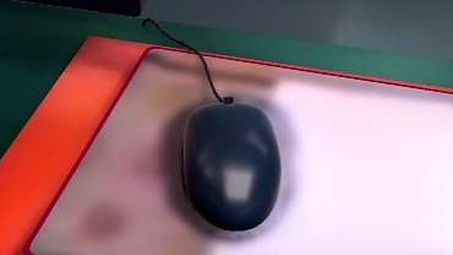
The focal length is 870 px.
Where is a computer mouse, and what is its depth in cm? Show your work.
Pixel: (213, 172)
Endpoints: (183, 164), (281, 164)
Span in the image = 281 - 183 = 98 px
Actual span ≈ 6.0 cm
Depth = focal length × actual span / span in the image = 870 × 6.0 / 98 = 53.3 cm
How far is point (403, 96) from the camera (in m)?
0.630
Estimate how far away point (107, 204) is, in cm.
53.0
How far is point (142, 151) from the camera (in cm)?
57.2
